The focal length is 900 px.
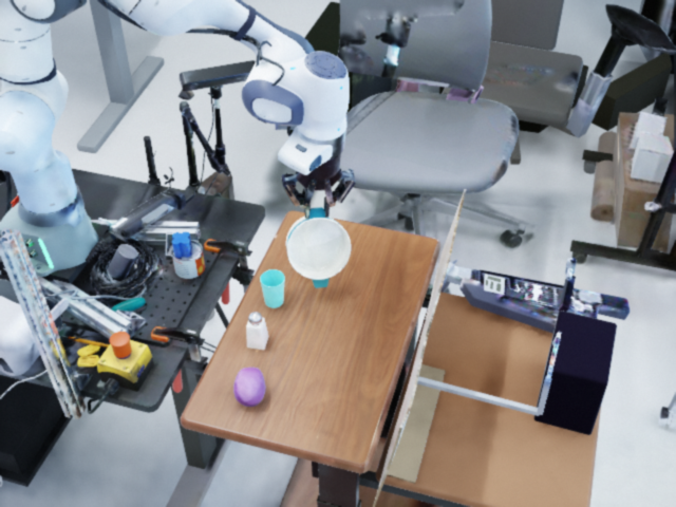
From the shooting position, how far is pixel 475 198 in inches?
126.83

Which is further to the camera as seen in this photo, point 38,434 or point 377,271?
point 38,434

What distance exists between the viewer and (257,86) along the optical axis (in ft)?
4.860

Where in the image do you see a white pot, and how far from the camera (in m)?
(322, 256), 1.804 m

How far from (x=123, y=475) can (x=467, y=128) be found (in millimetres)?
1377

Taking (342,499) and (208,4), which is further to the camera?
(342,499)

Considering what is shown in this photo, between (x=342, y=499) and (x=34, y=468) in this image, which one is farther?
(x=34, y=468)

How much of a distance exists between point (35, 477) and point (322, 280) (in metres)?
1.115

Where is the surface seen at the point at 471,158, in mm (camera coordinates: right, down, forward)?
(379, -268, 2544)

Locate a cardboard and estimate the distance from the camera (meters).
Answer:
(417,404), 1.752 meters

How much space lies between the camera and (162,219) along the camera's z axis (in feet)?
6.739

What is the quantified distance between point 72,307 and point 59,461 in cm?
78.2

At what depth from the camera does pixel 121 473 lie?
2376mm

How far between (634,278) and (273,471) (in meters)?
1.351

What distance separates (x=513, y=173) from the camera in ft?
10.904

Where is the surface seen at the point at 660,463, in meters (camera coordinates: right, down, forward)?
(0.862, 0.560, 2.400)

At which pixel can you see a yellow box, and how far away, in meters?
(131,356), 1.687 meters

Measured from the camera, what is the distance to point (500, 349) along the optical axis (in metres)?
1.858

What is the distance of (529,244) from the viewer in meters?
3.039

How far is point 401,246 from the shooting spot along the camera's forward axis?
191.6 cm
